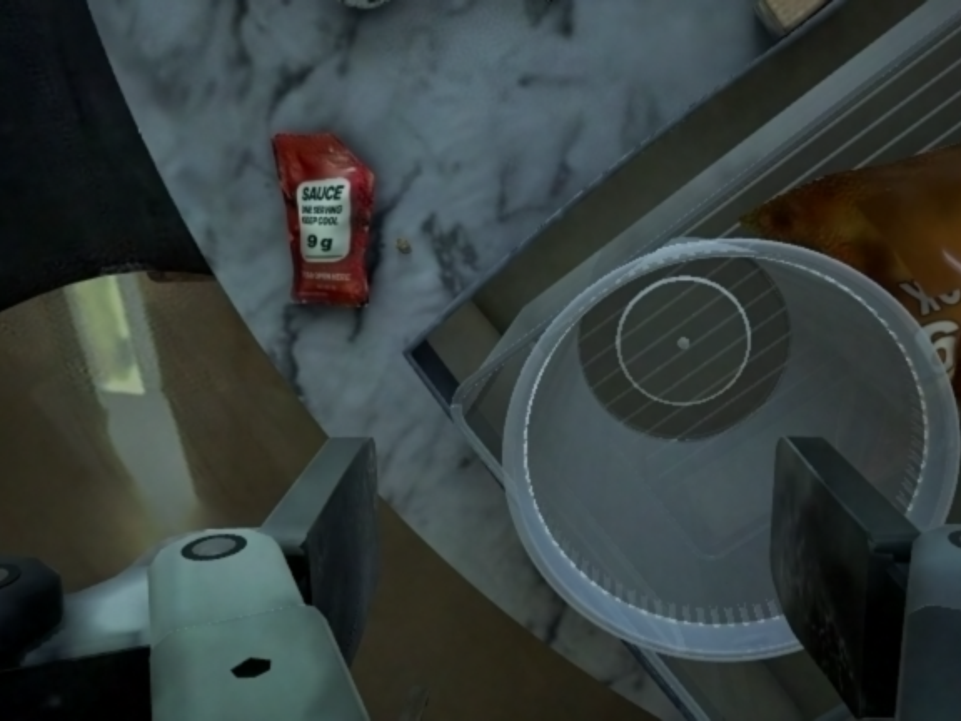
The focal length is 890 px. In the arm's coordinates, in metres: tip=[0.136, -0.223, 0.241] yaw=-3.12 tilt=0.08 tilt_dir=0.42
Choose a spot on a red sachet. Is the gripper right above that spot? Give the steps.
Red sachet: pixel (344, 191)
Where the gripper would land: (591, 295)
Gap right in the picture ≈ -0.100 m
Gap up in the picture ≈ 0.030 m
Picture right, in the arm's axes = (cos(yaw), sin(yaw)) = (cos(-3.12), sin(-3.12)) = (-1.000, -0.022)
Picture up, in the arm's axes = (-sin(yaw), cos(yaw)) = (0.022, -1.000)
Move = gap right × picture right + gap up × picture up = -0.100 × (-1.000, -0.022) + 0.030 × (0.022, -1.000) = (0.101, -0.028) m
New position = tip + move = (0.136, -0.223) + (0.101, -0.028) = (0.237, -0.251) m
Length of the move = √(0.101² + (-0.028)²) = 0.105 m
Lined up (within 0.02 m)? 0.105 ≥ 0.02, so no
